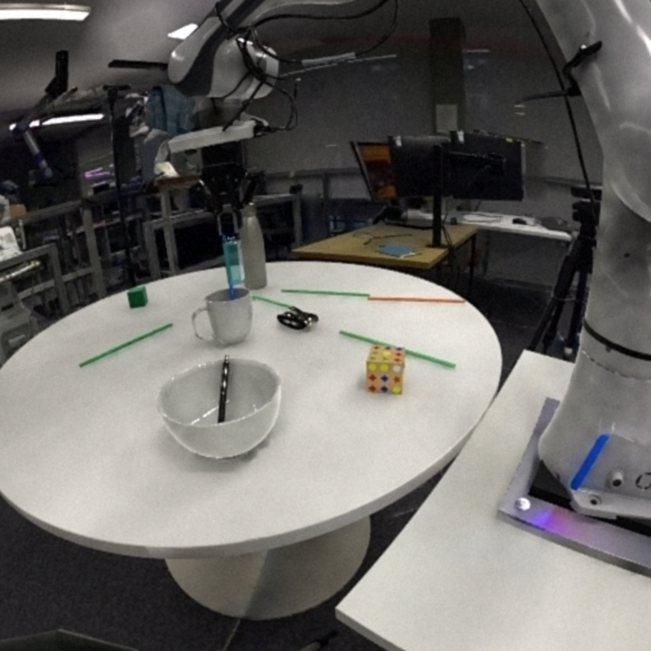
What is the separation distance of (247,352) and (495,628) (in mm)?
602

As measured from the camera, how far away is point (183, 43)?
0.411m

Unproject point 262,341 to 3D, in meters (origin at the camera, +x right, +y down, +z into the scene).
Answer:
(-0.127, 0.031, 0.758)

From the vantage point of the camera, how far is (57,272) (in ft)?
5.722

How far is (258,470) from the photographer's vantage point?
0.420 metres

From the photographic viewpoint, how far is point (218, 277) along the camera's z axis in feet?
4.130

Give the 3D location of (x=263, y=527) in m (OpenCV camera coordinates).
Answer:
(-0.063, 0.201, 0.341)

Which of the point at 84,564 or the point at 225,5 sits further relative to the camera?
the point at 84,564

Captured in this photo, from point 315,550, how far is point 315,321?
74.2 centimetres

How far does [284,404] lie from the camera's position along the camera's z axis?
547mm

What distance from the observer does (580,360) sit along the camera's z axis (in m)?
0.319

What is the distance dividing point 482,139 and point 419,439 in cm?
150.2

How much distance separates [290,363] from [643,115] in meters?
0.608

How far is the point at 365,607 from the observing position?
256 mm

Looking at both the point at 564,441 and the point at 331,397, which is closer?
the point at 564,441

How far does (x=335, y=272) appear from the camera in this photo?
1.226 metres

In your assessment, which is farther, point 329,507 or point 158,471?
point 158,471
